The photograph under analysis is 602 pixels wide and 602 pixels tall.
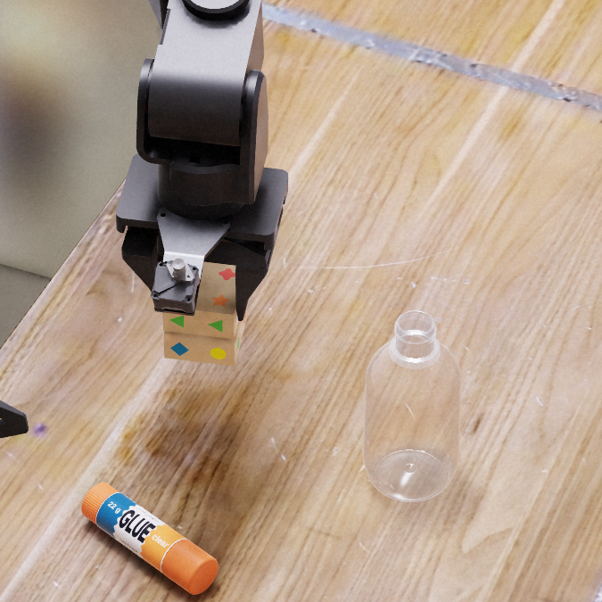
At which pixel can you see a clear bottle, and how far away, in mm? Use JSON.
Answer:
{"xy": [425, 444], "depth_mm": 2103}

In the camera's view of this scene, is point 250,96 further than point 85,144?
No

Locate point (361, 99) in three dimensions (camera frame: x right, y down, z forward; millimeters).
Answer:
(46, -153, 2463)

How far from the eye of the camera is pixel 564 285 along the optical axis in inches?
90.81

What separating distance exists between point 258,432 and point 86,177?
1.32 metres

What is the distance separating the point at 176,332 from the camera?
2136 millimetres

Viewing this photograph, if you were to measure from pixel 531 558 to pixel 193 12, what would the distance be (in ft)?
1.38

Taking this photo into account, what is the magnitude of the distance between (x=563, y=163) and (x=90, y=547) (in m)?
0.51

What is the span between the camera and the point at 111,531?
2.11 m

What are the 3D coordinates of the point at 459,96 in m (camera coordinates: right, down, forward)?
(0.120, -0.155, 2.465)

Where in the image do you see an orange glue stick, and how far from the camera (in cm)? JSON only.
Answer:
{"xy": [128, 520], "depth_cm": 209.9}

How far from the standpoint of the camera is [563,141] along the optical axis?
2.43 m

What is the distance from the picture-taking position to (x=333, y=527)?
2.13 m

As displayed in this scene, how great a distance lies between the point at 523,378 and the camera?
7.335ft

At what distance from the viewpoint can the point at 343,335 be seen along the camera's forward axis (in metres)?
2.27

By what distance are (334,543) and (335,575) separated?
0.093 feet

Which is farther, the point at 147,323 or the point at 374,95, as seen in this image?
the point at 374,95

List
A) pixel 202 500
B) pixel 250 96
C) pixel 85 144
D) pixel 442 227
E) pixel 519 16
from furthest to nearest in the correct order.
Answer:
pixel 85 144 → pixel 519 16 → pixel 442 227 → pixel 202 500 → pixel 250 96

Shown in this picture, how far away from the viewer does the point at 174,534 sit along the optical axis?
2.09 meters
